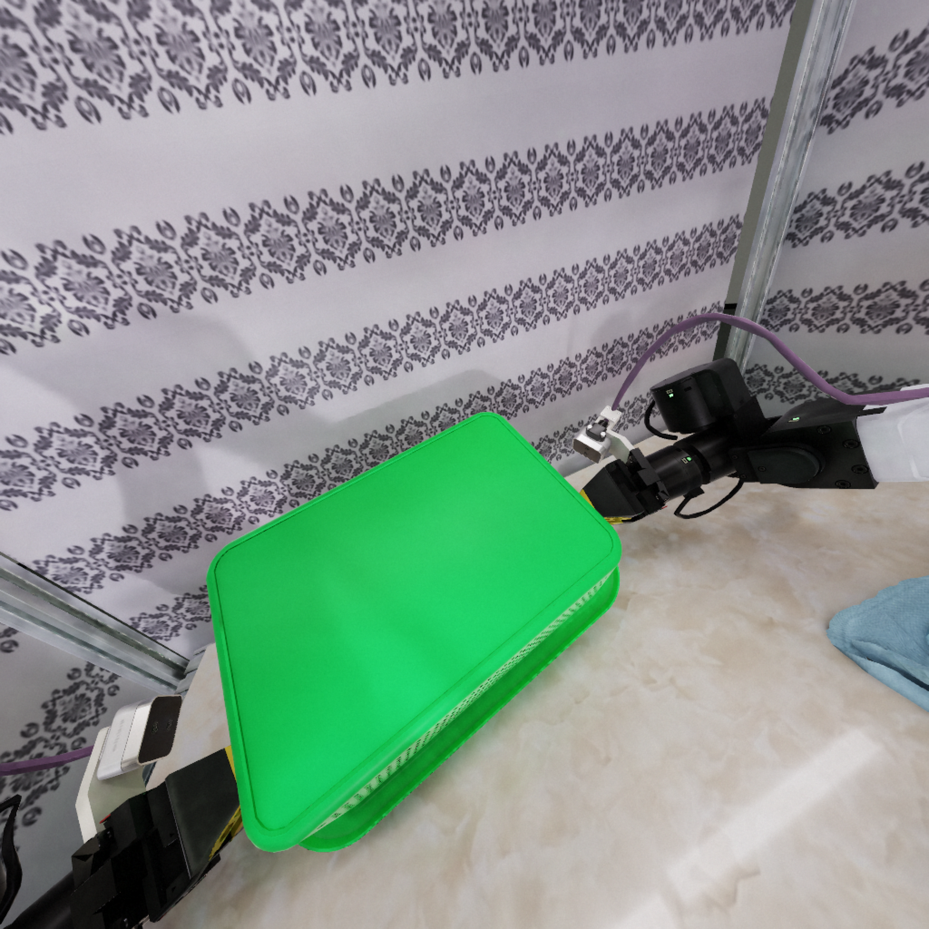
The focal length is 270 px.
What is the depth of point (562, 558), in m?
0.224
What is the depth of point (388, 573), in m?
0.220
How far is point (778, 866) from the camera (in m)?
0.191
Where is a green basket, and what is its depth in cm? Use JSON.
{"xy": [308, 634], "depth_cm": 19.9}
